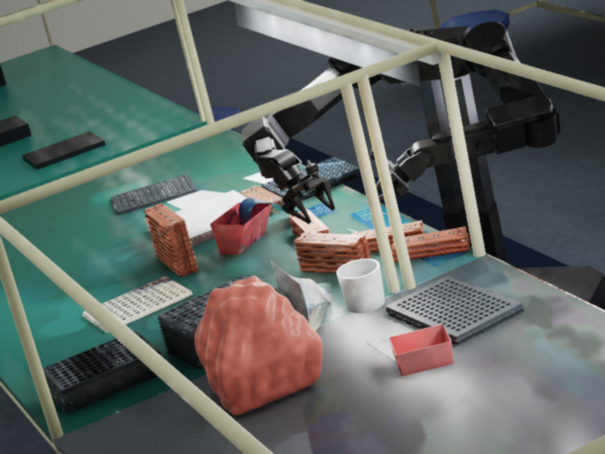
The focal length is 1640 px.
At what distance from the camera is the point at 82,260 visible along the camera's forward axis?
15.742ft

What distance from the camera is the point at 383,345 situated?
12.615 feet

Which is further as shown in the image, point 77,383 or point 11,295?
point 77,383

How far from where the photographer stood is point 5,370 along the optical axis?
4197 millimetres

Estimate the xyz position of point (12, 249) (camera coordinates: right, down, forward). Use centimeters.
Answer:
(-89.0, 6.9, 501.7)

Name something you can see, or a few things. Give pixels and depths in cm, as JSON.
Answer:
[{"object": "copper-orange block", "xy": [461, 234], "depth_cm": 422.9}, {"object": "red bag", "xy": [231, 341], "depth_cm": 362.3}, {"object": "dark grey grid tray", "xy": [476, 313], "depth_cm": 384.5}]

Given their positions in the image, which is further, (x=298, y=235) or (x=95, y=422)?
(x=298, y=235)

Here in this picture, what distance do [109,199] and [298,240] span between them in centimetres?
111.1

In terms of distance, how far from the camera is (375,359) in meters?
3.79

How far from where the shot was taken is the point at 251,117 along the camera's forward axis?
379.9 cm

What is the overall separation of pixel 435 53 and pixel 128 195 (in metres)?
1.55

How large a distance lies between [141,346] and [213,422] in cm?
33.0

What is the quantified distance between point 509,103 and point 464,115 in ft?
1.65

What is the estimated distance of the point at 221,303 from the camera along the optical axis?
12.036 ft

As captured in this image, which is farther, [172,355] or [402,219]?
[402,219]

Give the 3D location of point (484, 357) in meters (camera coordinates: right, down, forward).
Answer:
(0.409, 0.293, 3.684)

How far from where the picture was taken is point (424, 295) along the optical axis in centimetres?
400.2

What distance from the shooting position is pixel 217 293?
369.8cm
